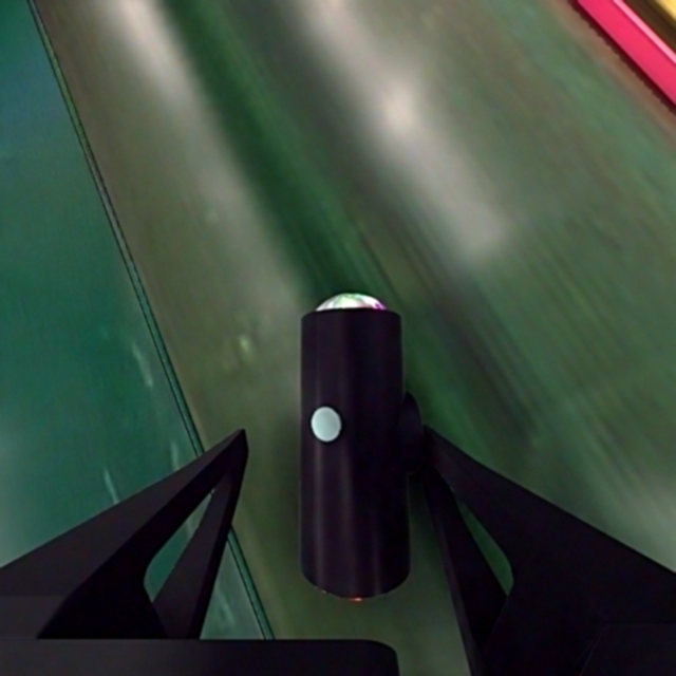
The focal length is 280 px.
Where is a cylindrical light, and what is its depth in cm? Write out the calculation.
Pixel: (379, 439)
Opposite edges: (360, 598), (363, 294)
Apparent span = √((363 - 360)² + (598 - 294)²) = 304 px
True span ≈ 10.2 cm
Distance from the camera = focal length · true span / apparent span = 280 · 10.2 / 304 = 9.4 cm
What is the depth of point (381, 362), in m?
0.102
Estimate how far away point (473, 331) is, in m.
0.136
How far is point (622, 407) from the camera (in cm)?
12.2
